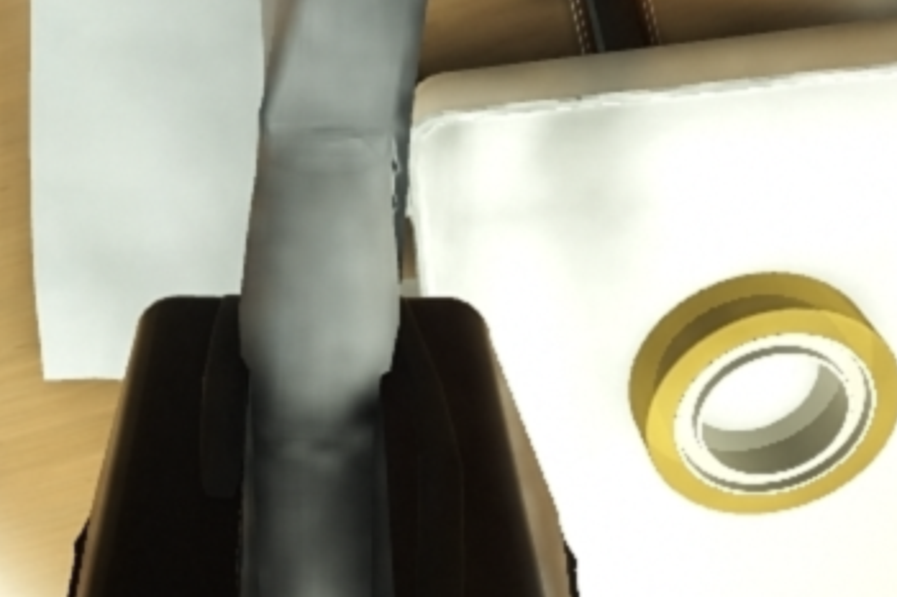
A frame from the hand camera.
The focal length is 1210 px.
The camera is separated from the yellow tape roll located at (x=716, y=462) by 22 cm.
Side to side, the width of the yellow tape roll located at (x=716, y=462) is about 4 cm.
